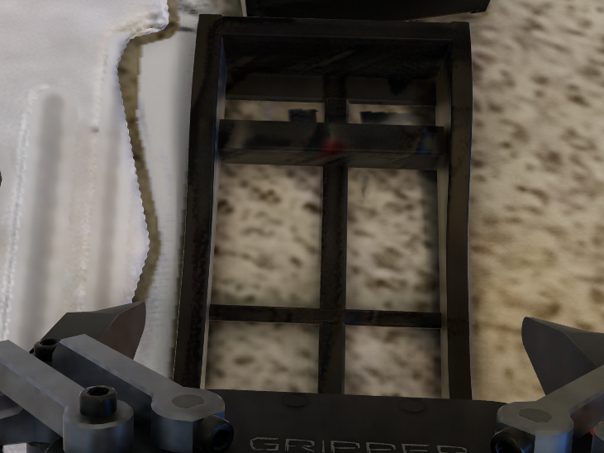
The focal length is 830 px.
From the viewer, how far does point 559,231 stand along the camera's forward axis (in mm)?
271

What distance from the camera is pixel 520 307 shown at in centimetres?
26.3

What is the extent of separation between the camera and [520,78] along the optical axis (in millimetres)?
287

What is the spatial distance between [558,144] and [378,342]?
0.091 metres

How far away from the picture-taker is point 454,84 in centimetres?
25.4

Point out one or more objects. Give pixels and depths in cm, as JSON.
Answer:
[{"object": "black tray", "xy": [244, 68], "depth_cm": 27.8}]

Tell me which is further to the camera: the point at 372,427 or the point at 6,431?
the point at 6,431

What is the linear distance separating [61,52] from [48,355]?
153mm

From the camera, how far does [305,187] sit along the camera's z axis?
274mm

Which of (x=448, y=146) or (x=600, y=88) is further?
(x=600, y=88)

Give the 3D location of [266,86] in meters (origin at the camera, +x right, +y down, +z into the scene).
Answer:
(-0.012, -0.047, 0.280)

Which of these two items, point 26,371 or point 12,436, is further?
point 12,436

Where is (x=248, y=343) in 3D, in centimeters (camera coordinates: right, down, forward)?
(-1.7, 3.6, 25.8)

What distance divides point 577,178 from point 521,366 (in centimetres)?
6.6

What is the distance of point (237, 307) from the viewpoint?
257 mm

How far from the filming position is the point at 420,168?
0.273m

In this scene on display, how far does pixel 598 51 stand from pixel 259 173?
12.5cm

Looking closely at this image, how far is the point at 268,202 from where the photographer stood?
10.70 inches
